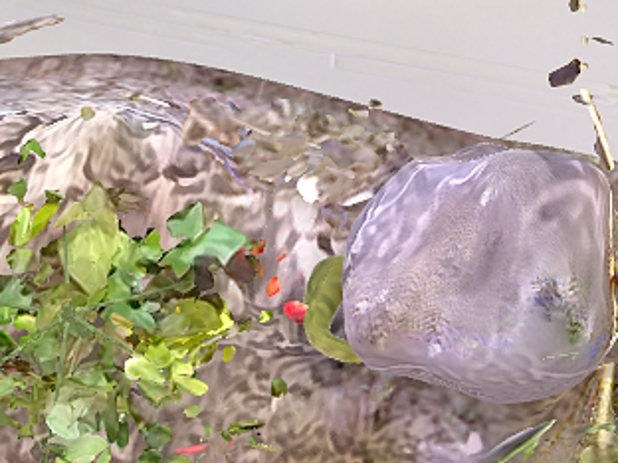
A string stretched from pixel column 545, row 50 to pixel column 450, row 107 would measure 0.2 feet.
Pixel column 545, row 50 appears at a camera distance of 5.9 feet.
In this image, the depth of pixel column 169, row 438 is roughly 5.5 feet.
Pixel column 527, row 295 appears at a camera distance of 5.4 feet.
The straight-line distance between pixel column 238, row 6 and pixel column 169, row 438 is 0.8 feet.
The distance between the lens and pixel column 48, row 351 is 5.6 feet.
